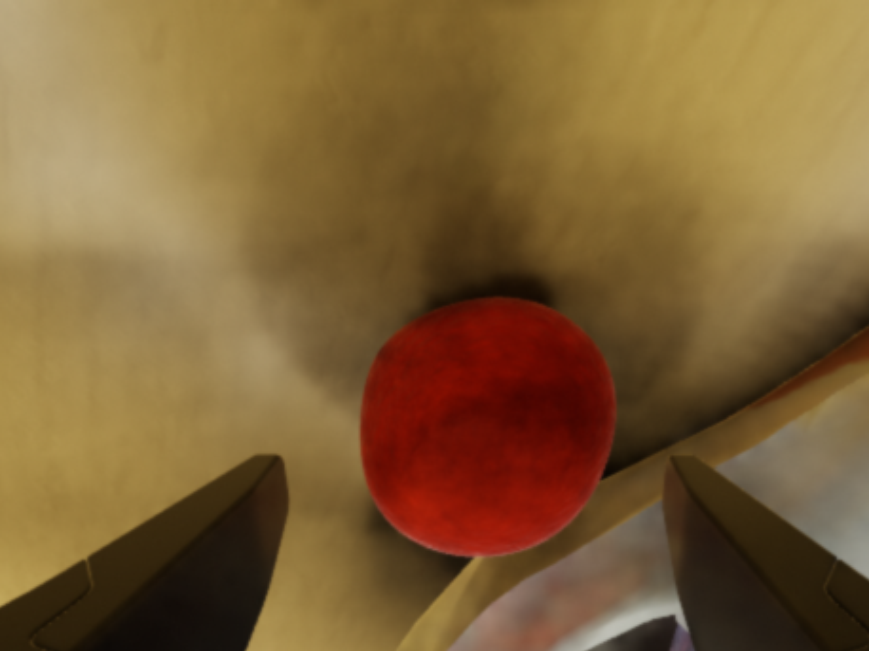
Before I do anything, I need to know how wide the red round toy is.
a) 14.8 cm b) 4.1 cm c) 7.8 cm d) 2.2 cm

b

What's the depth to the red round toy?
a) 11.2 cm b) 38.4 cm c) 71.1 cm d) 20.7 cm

a

